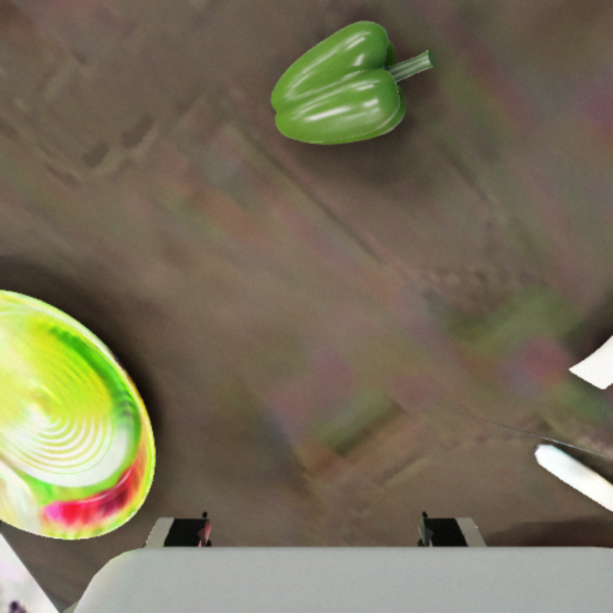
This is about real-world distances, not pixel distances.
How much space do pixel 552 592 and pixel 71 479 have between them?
13.60 inches

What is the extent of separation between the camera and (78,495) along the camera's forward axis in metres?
0.321

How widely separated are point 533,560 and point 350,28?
0.607ft

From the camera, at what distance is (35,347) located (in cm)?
28.9

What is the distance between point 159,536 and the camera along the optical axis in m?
0.118

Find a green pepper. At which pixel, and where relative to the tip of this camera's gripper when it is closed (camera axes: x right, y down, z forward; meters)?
(340,99), offset (0.011, -0.153, 0.045)

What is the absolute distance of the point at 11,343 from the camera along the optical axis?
29.1 cm

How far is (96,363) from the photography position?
283 millimetres

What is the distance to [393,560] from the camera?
0.205 feet

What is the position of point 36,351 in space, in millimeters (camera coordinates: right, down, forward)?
(-182, 30, 289)

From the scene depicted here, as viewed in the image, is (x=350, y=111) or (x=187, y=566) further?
(x=350, y=111)

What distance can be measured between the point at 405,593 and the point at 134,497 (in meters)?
0.285

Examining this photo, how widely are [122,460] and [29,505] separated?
0.295 ft

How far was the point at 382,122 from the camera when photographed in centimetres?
18.1

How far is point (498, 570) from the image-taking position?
0.061 metres

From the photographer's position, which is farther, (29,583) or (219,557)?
(29,583)

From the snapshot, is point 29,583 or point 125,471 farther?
point 29,583

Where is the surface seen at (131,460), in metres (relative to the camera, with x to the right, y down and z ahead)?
(-0.123, 0.108, 0.302)
